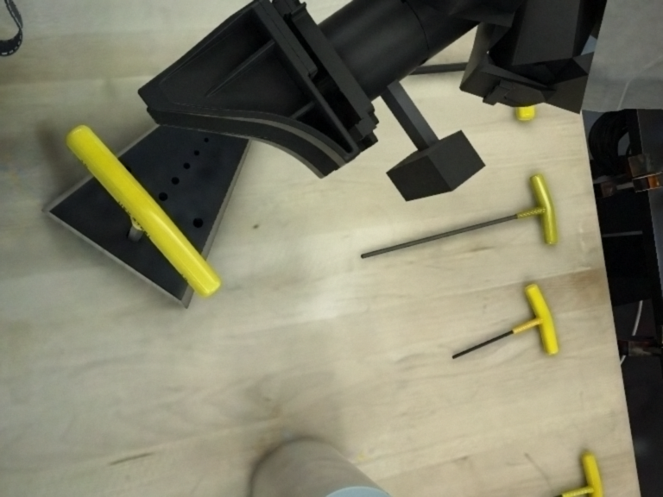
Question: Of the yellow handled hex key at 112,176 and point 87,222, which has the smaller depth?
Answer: the yellow handled hex key at 112,176

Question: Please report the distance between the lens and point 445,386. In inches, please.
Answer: 27 inches

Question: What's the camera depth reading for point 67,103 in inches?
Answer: 23 inches

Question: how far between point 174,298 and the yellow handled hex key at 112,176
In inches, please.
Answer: 8 inches

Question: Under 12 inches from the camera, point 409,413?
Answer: nope

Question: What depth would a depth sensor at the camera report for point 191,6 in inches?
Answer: 24 inches

